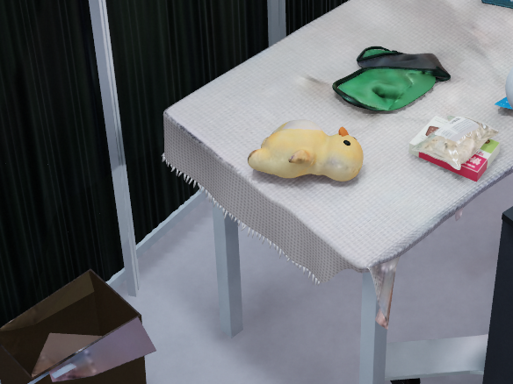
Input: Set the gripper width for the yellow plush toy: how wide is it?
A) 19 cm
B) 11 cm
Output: B)
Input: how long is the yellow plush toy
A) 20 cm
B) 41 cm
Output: A)
